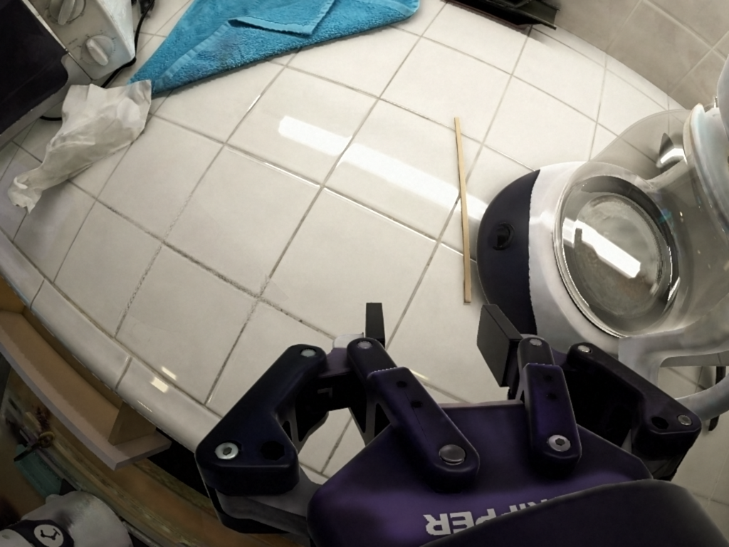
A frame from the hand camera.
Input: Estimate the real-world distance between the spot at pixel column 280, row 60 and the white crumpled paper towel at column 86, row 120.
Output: 0.234 meters.
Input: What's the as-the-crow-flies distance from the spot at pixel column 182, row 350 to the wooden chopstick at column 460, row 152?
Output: 0.304 meters.
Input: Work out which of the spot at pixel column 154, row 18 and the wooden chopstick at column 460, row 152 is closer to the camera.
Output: The wooden chopstick at column 460, row 152.
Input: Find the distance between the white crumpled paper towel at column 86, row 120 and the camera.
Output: 0.314 meters.
